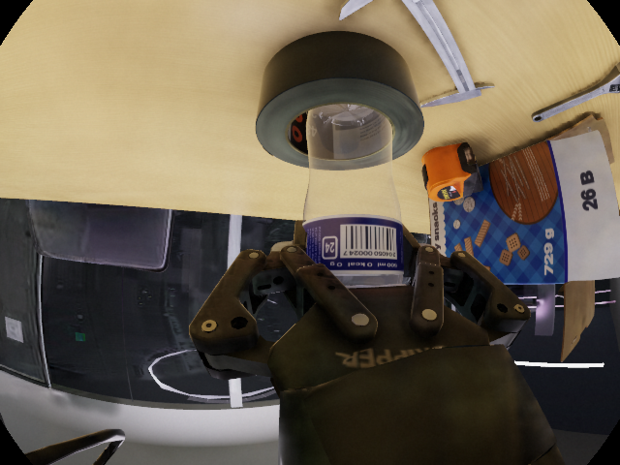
How much extra distance from the camera does the spot at (269, 64) have compared with the dark tape roll near (343, 68)? Use inches. Answer in JSON.
Answer: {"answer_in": 1.3}
Please report the distance between the lens and the orange tape measure near (453, 179). Use inches. Answer in JSON.
Answer: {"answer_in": 9.8}
distance from camera to the spot at (457, 95)? Use inches. Answer in JSON.
Answer: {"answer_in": 6.6}
Depth reading at the silver wrench near (557, 109)? Use inches. Answer in JSON.
Answer: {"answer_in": 5.4}
